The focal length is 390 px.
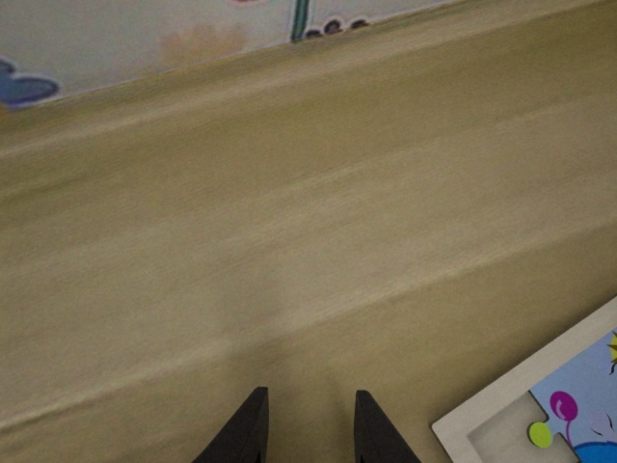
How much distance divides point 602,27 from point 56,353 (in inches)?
13.53

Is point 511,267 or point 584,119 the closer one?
point 511,267

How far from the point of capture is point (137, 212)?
19.1 cm

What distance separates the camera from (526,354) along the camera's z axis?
163 millimetres

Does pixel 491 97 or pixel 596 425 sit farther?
pixel 491 97

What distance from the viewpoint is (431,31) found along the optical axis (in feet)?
0.774

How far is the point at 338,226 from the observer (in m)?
0.187

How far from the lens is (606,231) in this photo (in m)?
0.184

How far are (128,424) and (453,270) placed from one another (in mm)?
153

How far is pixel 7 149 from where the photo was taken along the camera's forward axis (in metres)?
0.207

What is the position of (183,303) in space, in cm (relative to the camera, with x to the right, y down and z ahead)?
(-5.6, 3.2, 17.4)

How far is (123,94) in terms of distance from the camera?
22.0 cm

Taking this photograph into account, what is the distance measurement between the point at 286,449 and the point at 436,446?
0.191ft

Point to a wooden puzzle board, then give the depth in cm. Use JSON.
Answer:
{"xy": [461, 428], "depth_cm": 14.8}

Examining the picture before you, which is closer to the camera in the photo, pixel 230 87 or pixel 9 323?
pixel 9 323

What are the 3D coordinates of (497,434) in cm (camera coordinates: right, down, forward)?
(7.3, 7.8, 14.9)

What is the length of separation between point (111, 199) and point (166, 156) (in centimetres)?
3.5

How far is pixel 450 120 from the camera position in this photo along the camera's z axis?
210mm
